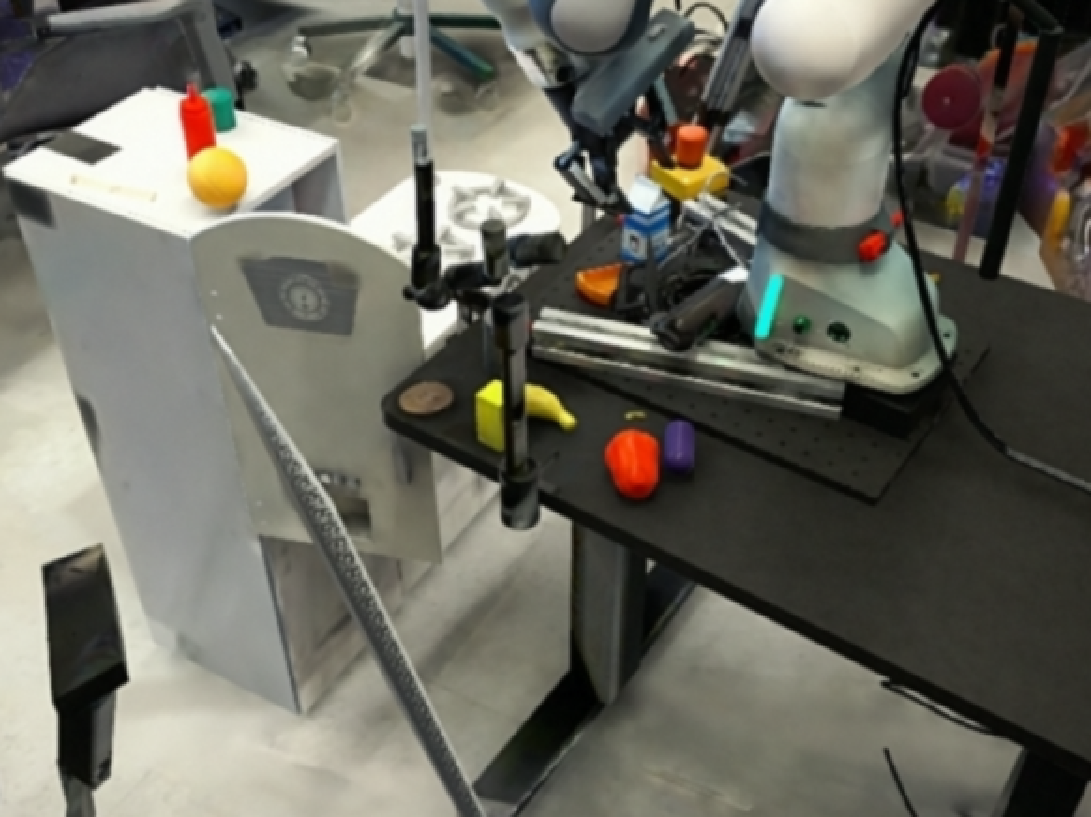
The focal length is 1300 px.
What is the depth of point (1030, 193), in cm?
293.9
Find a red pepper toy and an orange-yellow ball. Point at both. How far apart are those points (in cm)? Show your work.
Red pepper toy: at (642, 478), depth ≈ 122.7 cm
Orange-yellow ball: at (222, 171), depth ≈ 139.7 cm
Offset across the image ≈ 54.7 cm
Depth offset = 139.7 − 122.7 = 17.0 cm
Straight-line distance = √(offset across the image² + depth offset²) = √(54.7² + 17.0²) = 57.3 cm
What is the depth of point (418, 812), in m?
1.809
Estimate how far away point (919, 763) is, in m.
1.868
